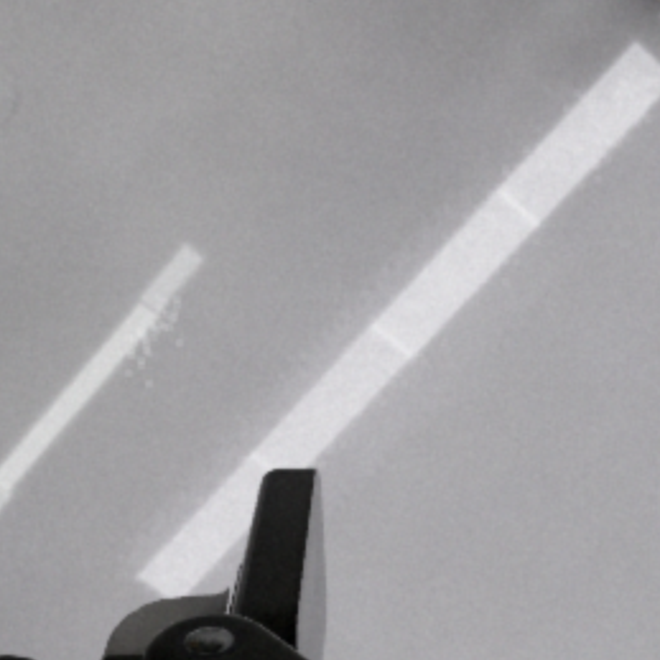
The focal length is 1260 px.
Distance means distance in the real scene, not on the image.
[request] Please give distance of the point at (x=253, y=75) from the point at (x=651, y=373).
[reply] 12.4 cm
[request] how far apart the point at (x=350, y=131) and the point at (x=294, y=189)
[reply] 2.0 cm
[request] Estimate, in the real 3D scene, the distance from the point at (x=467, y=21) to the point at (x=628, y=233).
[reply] 6.5 cm
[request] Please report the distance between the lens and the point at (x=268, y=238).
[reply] 30.8 cm
